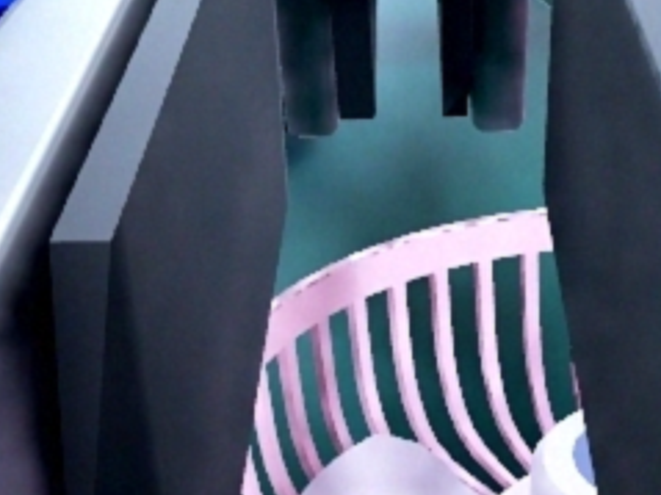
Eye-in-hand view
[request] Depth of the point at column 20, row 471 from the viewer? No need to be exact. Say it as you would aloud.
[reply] four centimetres
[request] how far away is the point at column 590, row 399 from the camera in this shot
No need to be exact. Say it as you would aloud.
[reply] seven centimetres
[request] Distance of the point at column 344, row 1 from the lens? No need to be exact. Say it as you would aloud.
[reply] ten centimetres
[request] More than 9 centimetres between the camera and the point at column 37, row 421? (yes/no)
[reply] no
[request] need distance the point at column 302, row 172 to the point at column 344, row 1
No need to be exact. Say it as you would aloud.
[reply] forty centimetres
